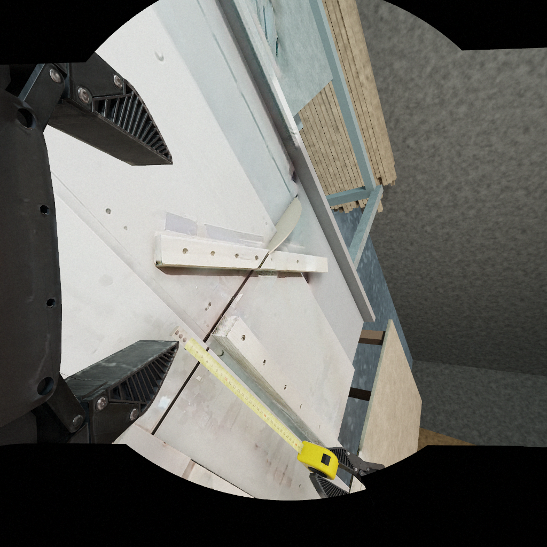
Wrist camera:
### Can you tell if the yellow tape measure @ <310, 458> is more than 90 centimetres away from the camera? Answer yes or no.
No

### How much distance separates the camera from pixel <167, 43>? Use cm. Just the number.
40.2

### Is pixel <118, 427> located more distant from the camera compared to pixel <201, 152>? Answer yes or no.
No

